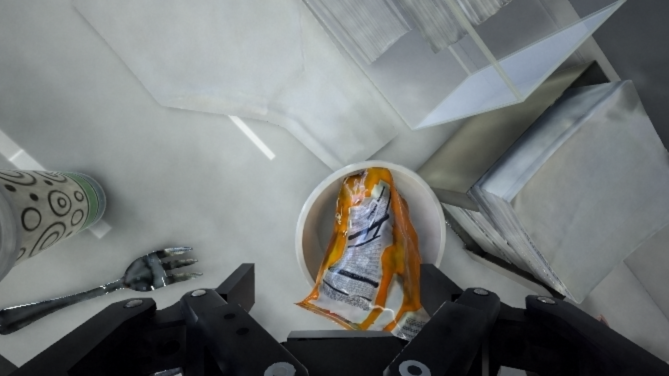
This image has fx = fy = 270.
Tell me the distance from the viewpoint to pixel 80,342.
0.069 m
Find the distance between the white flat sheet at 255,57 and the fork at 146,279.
0.261 m
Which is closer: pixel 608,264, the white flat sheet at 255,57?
pixel 608,264
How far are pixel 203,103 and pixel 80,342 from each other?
0.255 m
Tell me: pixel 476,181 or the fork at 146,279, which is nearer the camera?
pixel 476,181
